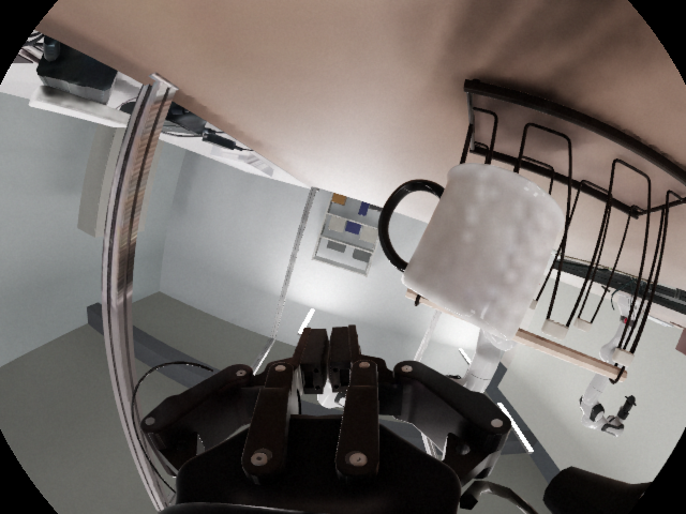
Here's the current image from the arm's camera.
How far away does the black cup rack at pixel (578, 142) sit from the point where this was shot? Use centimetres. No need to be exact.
14

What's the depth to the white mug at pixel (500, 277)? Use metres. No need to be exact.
0.12

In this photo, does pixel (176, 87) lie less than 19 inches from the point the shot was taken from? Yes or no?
Yes.

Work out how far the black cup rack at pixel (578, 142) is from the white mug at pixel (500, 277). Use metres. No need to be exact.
0.16

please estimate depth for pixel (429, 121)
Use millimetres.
251

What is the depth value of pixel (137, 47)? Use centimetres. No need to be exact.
16

